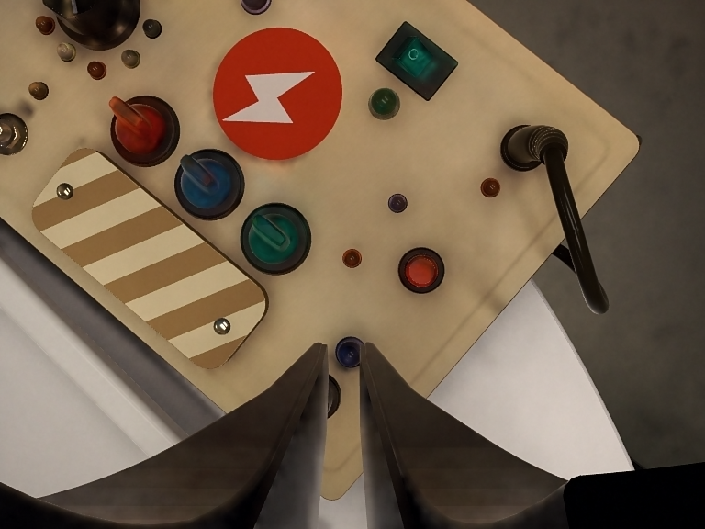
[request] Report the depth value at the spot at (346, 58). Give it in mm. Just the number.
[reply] 182
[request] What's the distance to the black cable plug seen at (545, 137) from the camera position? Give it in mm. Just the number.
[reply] 146
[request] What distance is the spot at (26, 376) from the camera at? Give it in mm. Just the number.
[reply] 220
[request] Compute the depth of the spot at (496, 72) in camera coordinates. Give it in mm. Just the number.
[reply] 178
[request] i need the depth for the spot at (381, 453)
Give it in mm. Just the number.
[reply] 66
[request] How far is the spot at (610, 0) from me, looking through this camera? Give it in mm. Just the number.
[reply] 902
